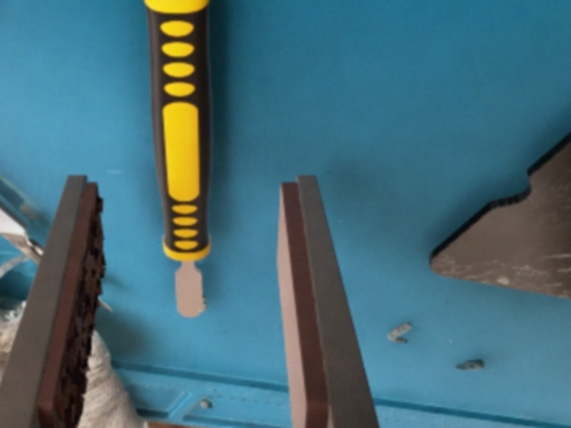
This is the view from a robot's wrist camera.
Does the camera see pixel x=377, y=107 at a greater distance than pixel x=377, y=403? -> no
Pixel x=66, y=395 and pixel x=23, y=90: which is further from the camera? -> pixel x=23, y=90
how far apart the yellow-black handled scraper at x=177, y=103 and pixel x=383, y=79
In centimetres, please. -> approximately 3.9 centimetres
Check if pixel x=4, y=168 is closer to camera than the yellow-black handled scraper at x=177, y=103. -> no
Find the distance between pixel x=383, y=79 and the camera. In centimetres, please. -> approximately 16.3 centimetres
